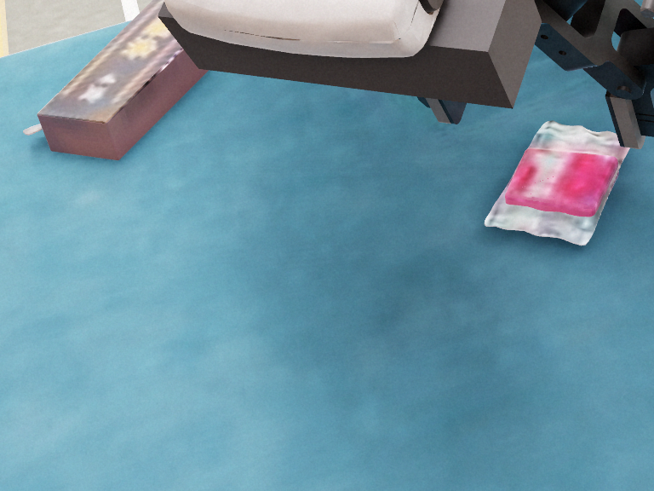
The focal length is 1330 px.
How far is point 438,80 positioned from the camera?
0.32m

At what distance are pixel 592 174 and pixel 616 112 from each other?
74mm

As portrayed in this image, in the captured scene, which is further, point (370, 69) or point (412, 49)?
point (370, 69)

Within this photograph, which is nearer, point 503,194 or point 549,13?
point 549,13

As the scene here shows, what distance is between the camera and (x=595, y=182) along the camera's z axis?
511 millimetres

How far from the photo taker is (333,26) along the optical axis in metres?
0.29

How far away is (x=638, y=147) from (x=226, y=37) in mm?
198

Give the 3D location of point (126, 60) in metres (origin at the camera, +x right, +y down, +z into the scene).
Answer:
(-0.094, -0.086, 0.623)

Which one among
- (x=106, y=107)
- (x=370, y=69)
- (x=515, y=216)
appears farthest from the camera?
(x=106, y=107)

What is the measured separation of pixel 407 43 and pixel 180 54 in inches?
13.42

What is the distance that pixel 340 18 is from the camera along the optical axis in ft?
0.96

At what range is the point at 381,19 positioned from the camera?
0.29 m

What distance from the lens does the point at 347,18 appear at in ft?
0.96

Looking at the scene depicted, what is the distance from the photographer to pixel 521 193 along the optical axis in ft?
1.69

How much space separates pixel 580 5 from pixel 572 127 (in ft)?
0.52

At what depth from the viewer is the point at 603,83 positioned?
42.8 cm

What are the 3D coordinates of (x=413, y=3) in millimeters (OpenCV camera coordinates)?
(19, -53, 293)
